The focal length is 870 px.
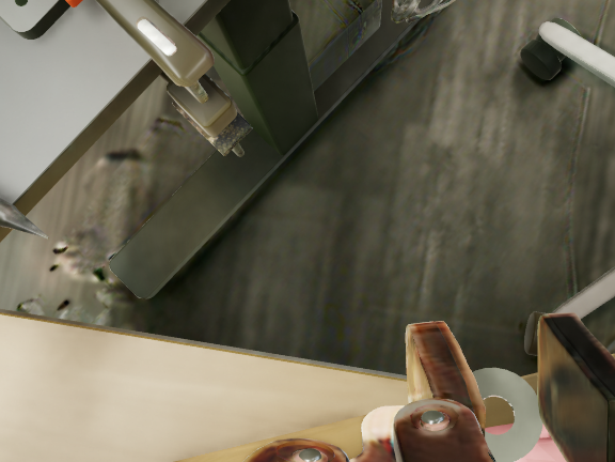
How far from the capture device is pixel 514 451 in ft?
0.548

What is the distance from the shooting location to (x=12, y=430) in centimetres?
53.9

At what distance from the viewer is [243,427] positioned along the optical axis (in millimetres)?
532

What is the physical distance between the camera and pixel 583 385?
142 mm

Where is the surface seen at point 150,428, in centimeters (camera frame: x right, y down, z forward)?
(-9.7, 12.1, 53.5)

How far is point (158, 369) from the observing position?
53.8 centimetres

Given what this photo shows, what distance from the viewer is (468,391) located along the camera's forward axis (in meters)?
0.139

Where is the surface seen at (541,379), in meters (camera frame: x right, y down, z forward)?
(0.045, 0.028, 0.167)

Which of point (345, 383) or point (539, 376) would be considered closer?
point (539, 376)

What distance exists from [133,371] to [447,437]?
0.441 metres

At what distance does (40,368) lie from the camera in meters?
0.542

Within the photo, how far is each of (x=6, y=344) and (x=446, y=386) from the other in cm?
45.7

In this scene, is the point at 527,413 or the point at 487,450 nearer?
the point at 487,450

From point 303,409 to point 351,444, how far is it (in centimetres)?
8.8

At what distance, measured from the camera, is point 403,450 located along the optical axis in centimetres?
11.8

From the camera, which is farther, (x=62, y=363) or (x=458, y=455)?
(x=62, y=363)

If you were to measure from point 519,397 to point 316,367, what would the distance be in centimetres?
36.8
